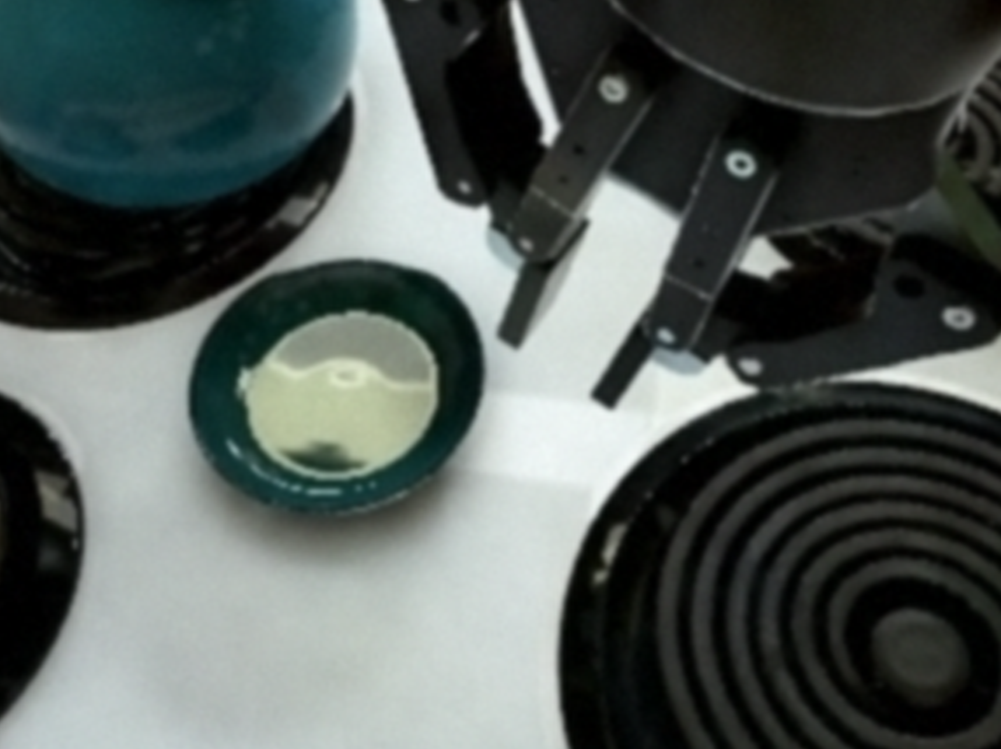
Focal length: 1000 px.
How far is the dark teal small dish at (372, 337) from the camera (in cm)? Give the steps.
Actual span: about 12.6 cm
Opposite edges: (189, 386), (483, 386)
Apparent span = 483 - 189 = 294 px
Distance = focal length * actual span / apparent span = 1000 * 12.6 / 294 = 42.9 cm
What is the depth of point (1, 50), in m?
0.436
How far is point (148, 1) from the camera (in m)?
0.426
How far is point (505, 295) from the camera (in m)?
0.468
